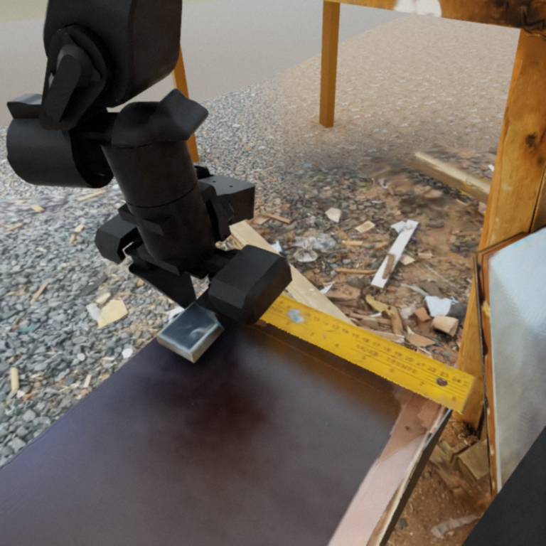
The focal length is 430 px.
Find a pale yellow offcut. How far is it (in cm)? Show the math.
Position in the image: (114, 311)
Endpoints: (103, 319), (121, 307)
Size in the image = √((121 - 103)² + (319 - 307)²) = 22 px
True size ≈ 6.3 cm
Distance from the camera = focal length × true size / size in the image = 430 × 6.3 / 22 = 123.1 cm
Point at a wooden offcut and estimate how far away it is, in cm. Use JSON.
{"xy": [443, 326], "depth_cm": 114.7}
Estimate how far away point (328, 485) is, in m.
0.320
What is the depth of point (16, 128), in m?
0.307
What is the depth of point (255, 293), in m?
0.313
